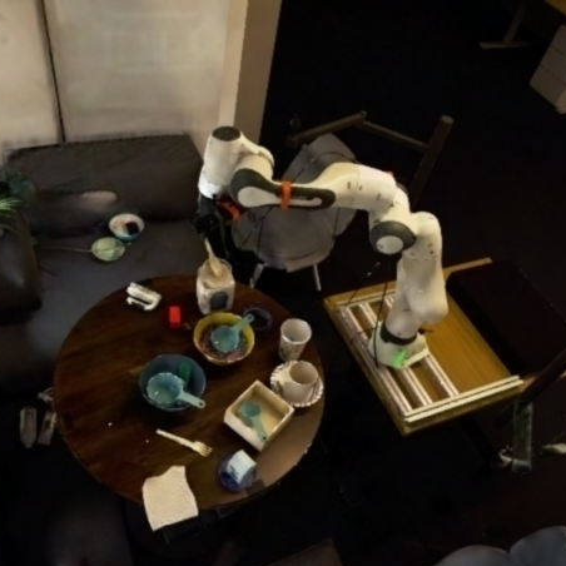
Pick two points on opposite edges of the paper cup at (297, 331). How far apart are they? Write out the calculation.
Actual span ~ 8.7 cm
Edge pixels: (280, 331), (310, 331)
Span in pixels = 310 - 280 = 30 px
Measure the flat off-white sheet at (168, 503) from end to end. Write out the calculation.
Actual span ~ 11.7 cm
Edge pixels: (160, 476), (175, 522)
Span in pixels = sqrt((175 - 160)**2 + (522 - 476)**2) = 48 px
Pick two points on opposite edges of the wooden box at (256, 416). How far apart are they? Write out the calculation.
Actual span ~ 14.4 cm
Edge pixels: (241, 435), (275, 394)
Span in pixels = sqrt((275 - 241)**2 + (435 - 394)**2) = 53 px
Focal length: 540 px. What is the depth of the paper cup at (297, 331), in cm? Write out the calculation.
Distance = focal length * actual span / span in pixels = 540 * 8.7 / 30 = 156.6 cm
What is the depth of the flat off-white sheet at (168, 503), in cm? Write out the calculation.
Distance = focal length * actual span / span in pixels = 540 * 11.7 / 48 = 131.6 cm
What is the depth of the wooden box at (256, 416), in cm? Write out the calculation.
Distance = focal length * actual span / span in pixels = 540 * 14.4 / 53 = 146.7 cm
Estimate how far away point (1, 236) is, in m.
2.335
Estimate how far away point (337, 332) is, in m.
2.090
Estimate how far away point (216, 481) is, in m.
1.363
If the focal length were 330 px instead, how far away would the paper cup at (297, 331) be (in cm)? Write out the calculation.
Distance = focal length * actual span / span in pixels = 330 * 8.7 / 30 = 95.7 cm
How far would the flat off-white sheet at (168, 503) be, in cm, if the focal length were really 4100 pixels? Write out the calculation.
Distance = focal length * actual span / span in pixels = 4100 * 11.7 / 48 = 999.4 cm
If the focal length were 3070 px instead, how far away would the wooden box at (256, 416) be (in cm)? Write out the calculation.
Distance = focal length * actual span / span in pixels = 3070 * 14.4 / 53 = 834.1 cm
